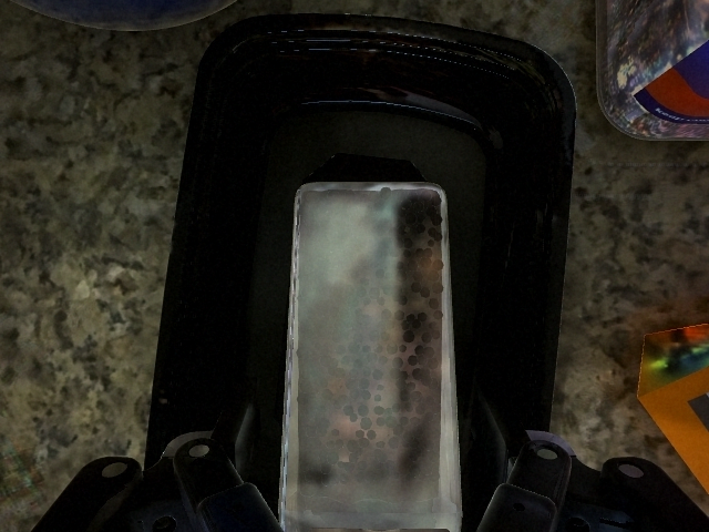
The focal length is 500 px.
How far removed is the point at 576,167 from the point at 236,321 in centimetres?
17.2

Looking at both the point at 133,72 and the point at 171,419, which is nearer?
the point at 171,419

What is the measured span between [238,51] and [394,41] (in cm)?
6.2

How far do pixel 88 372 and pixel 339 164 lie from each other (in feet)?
0.496

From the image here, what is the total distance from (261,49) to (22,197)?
0.449 feet

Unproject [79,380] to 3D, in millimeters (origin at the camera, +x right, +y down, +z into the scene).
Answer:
(-128, 53, 231)

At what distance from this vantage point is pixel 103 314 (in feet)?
0.763

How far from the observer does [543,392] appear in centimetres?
18.3

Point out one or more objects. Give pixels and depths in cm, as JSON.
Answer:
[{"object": "seasoning bottle", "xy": [387, 405], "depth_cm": 15.3}]

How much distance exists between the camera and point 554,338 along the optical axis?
184 mm

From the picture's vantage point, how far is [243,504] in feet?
0.321

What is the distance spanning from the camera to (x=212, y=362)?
0.211m

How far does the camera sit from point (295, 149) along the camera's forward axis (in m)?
0.232

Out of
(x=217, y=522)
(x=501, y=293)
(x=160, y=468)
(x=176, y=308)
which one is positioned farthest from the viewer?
(x=501, y=293)

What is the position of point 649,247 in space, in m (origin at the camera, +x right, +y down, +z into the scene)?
(0.135, -0.008, 0.229)

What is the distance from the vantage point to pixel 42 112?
238 millimetres

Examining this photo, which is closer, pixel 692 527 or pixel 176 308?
pixel 692 527

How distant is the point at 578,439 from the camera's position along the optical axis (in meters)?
0.225
